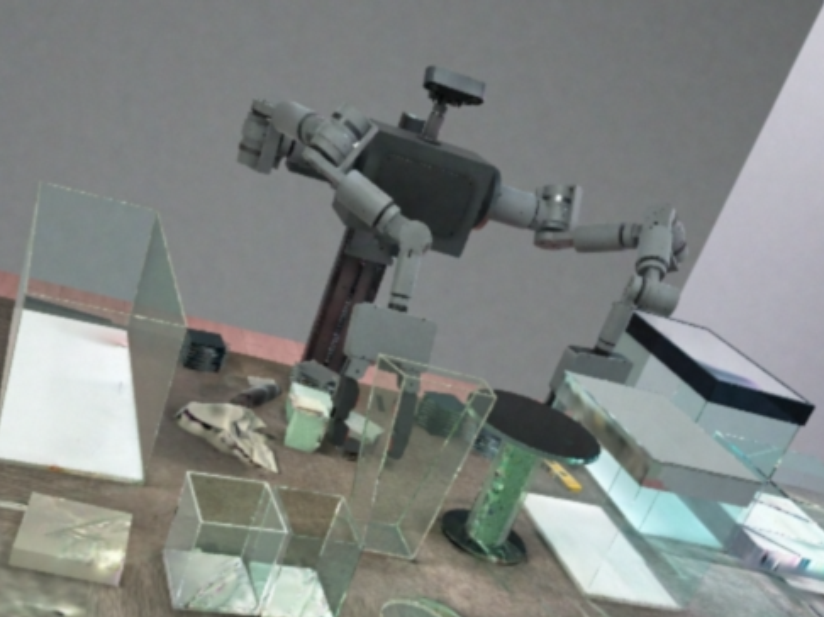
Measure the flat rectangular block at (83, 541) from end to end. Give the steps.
Physical size ≈ 15.5 cm
Edges: (18, 527), (125, 551)
Apparent size = √((125 - 18)² + (551 - 527)²) = 110 px
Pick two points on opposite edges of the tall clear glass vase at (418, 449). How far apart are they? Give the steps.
Physical size ≈ 34.2 cm
Edges: (392, 555), (439, 368)
Apparent size = √((439 - 392)² + (555 - 368)²) = 193 px
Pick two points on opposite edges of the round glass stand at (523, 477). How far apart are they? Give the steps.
Physical size ≈ 32.8 cm
Edges: (490, 564), (552, 406)
Apparent size = √((552 - 490)² + (564 - 406)²) = 170 px
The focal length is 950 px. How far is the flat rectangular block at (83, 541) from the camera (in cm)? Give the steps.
Distance from the camera = focal length · physical size / apparent size = 950 · 15.5 / 110 = 133.9 cm
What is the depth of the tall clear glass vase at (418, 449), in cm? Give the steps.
Distance from the camera = focal length · physical size / apparent size = 950 · 34.2 / 193 = 168.3 cm
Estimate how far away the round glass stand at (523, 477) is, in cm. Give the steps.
Distance from the camera = focal length · physical size / apparent size = 950 · 32.8 / 170 = 183.3 cm
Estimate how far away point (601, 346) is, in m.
2.155
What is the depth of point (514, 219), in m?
2.454
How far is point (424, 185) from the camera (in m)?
2.321
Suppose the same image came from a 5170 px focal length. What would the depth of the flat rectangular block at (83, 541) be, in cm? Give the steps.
Distance from the camera = focal length · physical size / apparent size = 5170 · 15.5 / 110 = 728.5 cm
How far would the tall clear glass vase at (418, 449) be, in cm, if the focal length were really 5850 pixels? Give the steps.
Distance from the camera = focal length · physical size / apparent size = 5850 · 34.2 / 193 = 1036.6 cm
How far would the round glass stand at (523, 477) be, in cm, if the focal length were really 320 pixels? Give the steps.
Distance from the camera = focal length · physical size / apparent size = 320 · 32.8 / 170 = 61.7 cm
